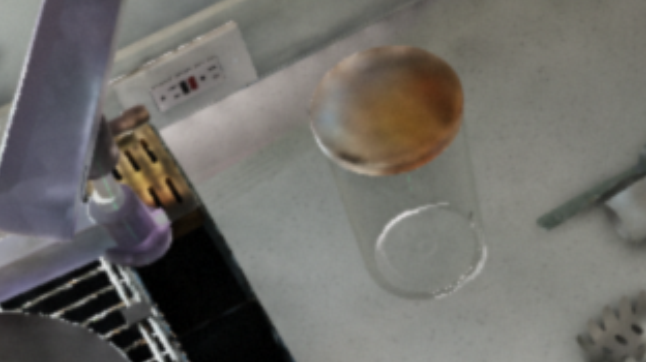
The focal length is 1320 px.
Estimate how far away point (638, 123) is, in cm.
123.2
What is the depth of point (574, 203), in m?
1.184
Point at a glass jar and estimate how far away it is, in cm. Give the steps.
Location: (431, 247)
Edges: (354, 233), (477, 202)
Apparent span = √((477 - 354)² + (233 - 202)²) = 127 px
Real span ≈ 10.6 cm
Depth = focal length · real span / apparent span = 1320 · 10.6 / 127 = 110.2 cm
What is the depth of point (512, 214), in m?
1.191
